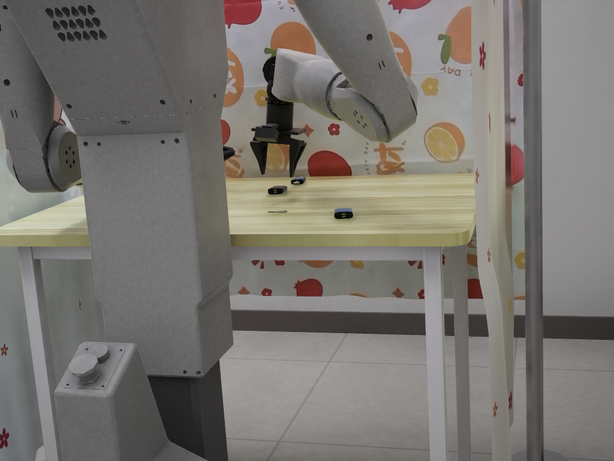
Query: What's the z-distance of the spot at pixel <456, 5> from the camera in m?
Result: About 1.99 metres
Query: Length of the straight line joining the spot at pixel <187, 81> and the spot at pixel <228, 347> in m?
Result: About 0.47 metres
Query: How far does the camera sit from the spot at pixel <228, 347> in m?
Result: About 1.53 metres
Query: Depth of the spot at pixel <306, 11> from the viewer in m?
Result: About 1.36 metres
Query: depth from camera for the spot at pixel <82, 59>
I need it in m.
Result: About 1.25 metres
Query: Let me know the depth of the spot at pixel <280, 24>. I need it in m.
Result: About 2.04 metres
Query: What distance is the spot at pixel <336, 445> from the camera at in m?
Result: About 2.39 metres
